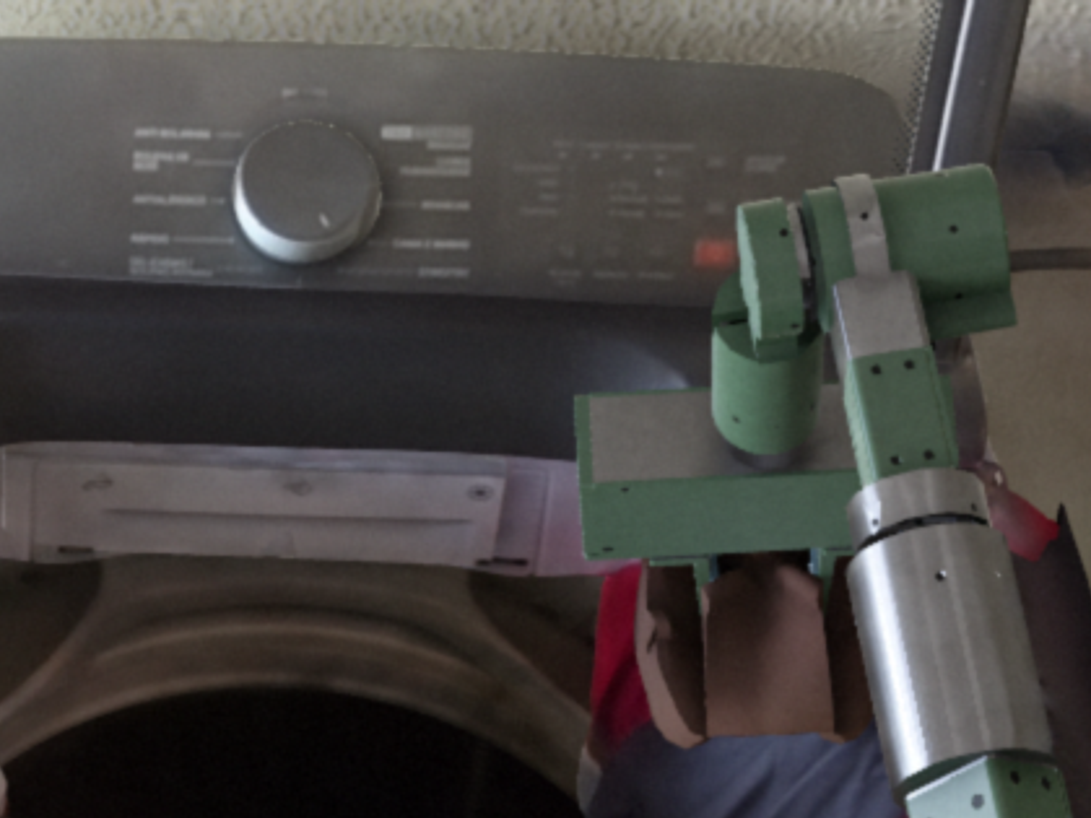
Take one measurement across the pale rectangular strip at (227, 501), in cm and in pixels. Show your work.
Physical span ≈ 24.7 cm
Edges: (2, 492), (501, 512)
Span in pixels = √((501 - 2)² + (512 - 492)²) = 499 px
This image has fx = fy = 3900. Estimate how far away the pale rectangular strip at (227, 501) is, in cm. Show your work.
Distance = focal length × physical span / span in pixels = 3900 × 24.7 / 499 = 193.0 cm
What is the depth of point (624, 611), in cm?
197.8
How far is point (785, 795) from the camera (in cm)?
180.7
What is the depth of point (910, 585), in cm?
138.3
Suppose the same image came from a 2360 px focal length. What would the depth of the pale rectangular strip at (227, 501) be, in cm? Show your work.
Distance = focal length × physical span / span in pixels = 2360 × 24.7 / 499 = 116.8 cm
